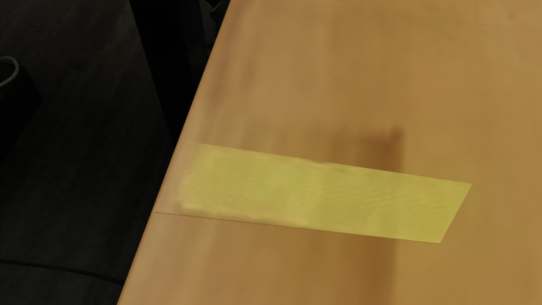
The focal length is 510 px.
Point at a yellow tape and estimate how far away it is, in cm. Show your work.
Location: (318, 203)
Edge pixels: (169, 176), (458, 208)
Apparent size = sqrt((458 - 169)**2 + (208 - 176)**2) = 291 px
Actual size ~ 8.8 cm
Distance from the camera = focal length * actual size / apparent size = 510 * 8.8 / 291 = 15.4 cm
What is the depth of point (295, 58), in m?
0.184
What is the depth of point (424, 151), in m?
0.164
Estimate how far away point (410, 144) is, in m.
0.165
